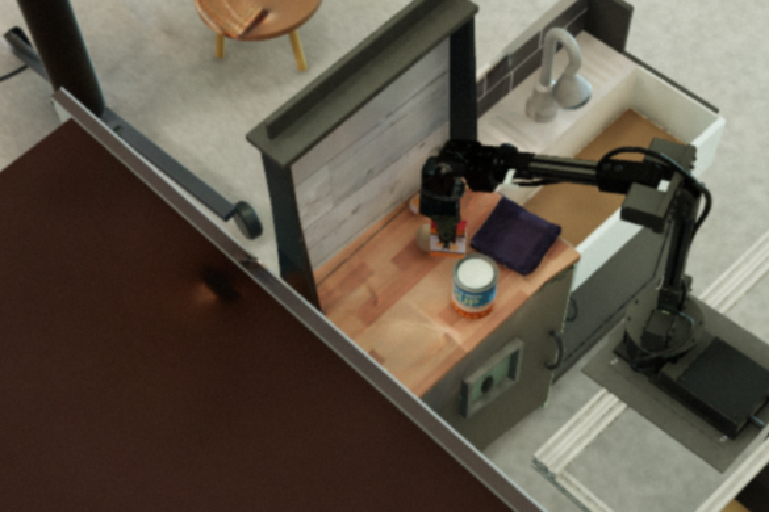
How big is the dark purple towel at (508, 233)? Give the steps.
Real size ≈ 10.5 cm
Endpoints: (485, 221), (545, 253)
Apparent size = √((545 - 485)² + (253 - 221)²) = 68 px
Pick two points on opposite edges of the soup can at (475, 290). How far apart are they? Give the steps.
Real size ≈ 9.9 cm
Endpoints: (475, 253), (475, 318)
Apparent size = 318 - 253 = 65 px
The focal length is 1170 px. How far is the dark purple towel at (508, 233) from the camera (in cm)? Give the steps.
Distance = focal length × real size / apparent size = 1170 × 10.5 / 68 = 180.7 cm
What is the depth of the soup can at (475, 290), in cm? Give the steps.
Distance = focal length × real size / apparent size = 1170 × 9.9 / 65 = 178.2 cm
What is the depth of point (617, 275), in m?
2.056
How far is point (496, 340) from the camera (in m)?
1.791
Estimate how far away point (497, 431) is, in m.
2.128
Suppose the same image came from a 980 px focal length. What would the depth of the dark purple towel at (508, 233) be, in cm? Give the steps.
Distance = focal length × real size / apparent size = 980 × 10.5 / 68 = 151.3 cm
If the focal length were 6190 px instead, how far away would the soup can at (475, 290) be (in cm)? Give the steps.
Distance = focal length × real size / apparent size = 6190 × 9.9 / 65 = 942.8 cm
